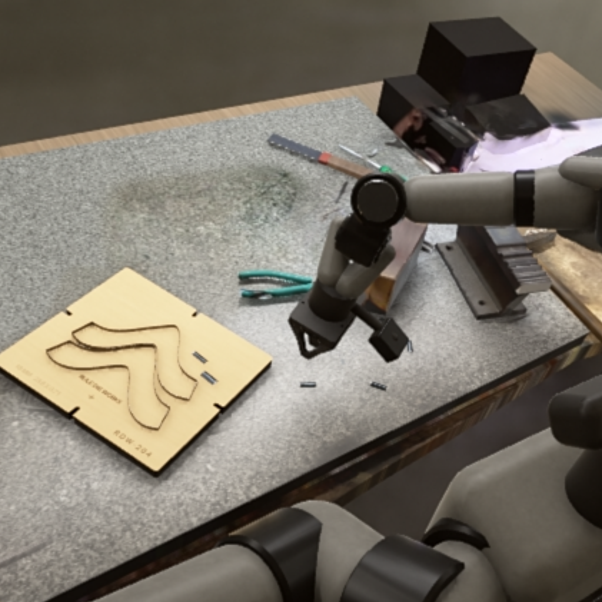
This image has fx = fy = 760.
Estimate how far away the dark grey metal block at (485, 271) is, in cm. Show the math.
Actual size ≈ 13.1 cm
Edge pixels: (459, 288), (525, 248)
Apparent size = √((525 - 459)² + (288 - 248)²) = 77 px
Distance from the camera = focal length × actual size / apparent size = 760 × 13.1 / 77 = 129.3 cm
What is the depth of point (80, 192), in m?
1.213
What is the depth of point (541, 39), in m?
2.457
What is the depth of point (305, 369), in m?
1.078
